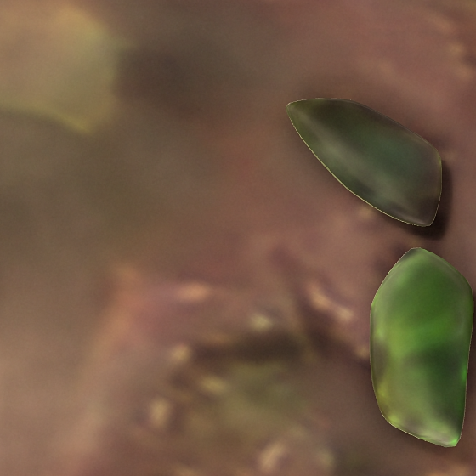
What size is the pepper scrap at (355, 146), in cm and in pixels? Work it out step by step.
True size: about 4.7 cm
Endpoints: (287, 105), (440, 197)
Size in the image = sqrt((440 - 287)^2 + (197 - 105)^2) = 179 px
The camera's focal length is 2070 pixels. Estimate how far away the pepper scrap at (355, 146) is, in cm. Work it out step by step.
Distance from the camera = focal length * true size / size in the image = 2070 * 4.7 / 179 = 54.4 cm
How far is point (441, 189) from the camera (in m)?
0.536
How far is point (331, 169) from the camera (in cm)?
53.8
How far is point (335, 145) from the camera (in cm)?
53.8
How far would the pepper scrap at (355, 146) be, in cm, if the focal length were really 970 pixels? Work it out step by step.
Distance from the camera = focal length * true size / size in the image = 970 * 4.7 / 179 = 25.5 cm
